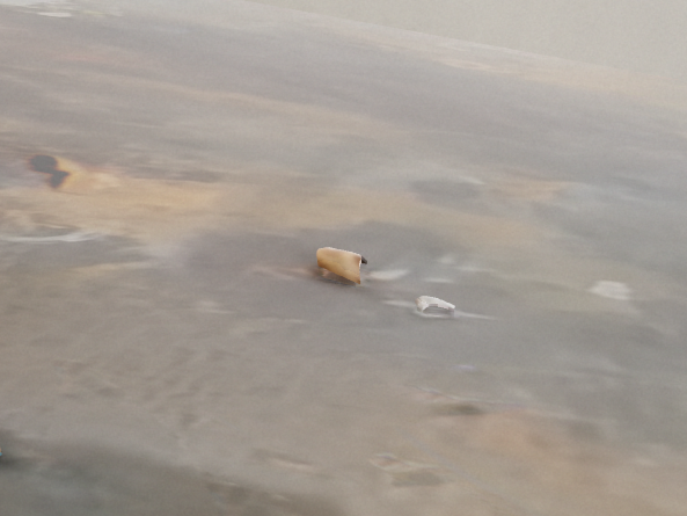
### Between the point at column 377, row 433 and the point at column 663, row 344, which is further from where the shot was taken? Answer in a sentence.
The farther one is the point at column 663, row 344.

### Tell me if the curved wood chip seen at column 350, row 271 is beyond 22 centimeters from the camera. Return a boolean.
True

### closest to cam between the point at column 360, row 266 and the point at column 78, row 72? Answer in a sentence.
The point at column 360, row 266 is closer.

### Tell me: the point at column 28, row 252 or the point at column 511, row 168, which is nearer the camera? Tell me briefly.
Going with the point at column 28, row 252.

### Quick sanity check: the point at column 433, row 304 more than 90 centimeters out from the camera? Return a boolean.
False

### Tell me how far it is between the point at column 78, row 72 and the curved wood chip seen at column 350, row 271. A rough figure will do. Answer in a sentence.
The distance is about 24 centimeters.

